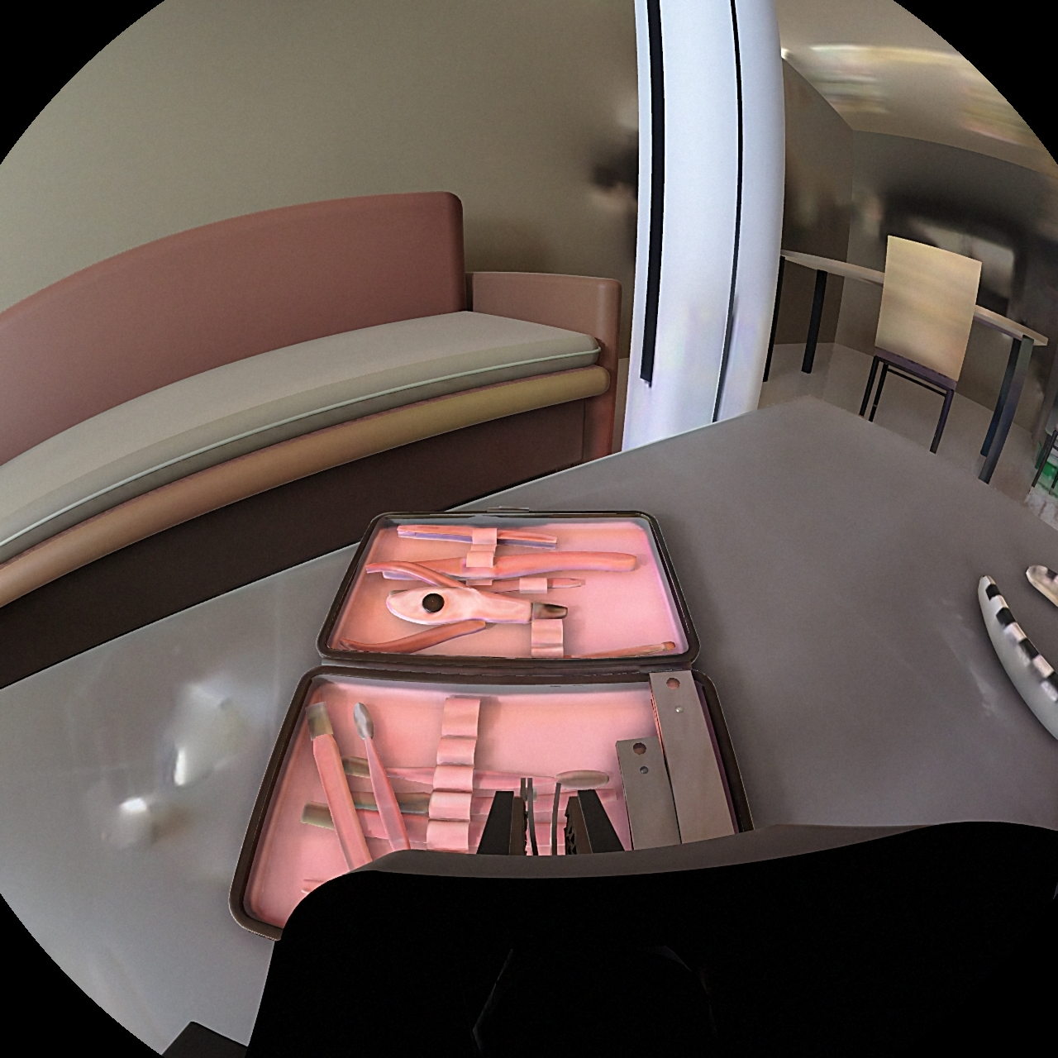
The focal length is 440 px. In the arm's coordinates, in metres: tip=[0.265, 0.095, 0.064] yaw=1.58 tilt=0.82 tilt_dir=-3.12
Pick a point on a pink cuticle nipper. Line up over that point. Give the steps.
Pink cuticle nipper: at (448, 603)
Where the gripper would land: (543, 860)
Offset right in the image ~ -0.038 m
Offset up in the image ~ 0.099 m
Image right, in the arm's axes = (cos(yaw), sin(yaw)) = (cos(1.58), sin(1.58)) = (-0.009, 1.000)
Image up, in the arm's axes = (-sin(yaw), cos(yaw)) = (-1.000, -0.009)
Move = offset right * image right + offset up * image up = -0.038 * (-0.009, 1.000) + 0.099 * (-1.000, -0.009) = (-0.099, -0.039) m
New position = tip + move = (0.265, 0.095) + (-0.099, -0.039) = (0.166, 0.056) m
Distance to move = sqrt((-0.099)**2 + (-0.039)**2) = 0.106 m
Lined up to begin with (within 0.02 m)? 0.106 >= 0.02, so no
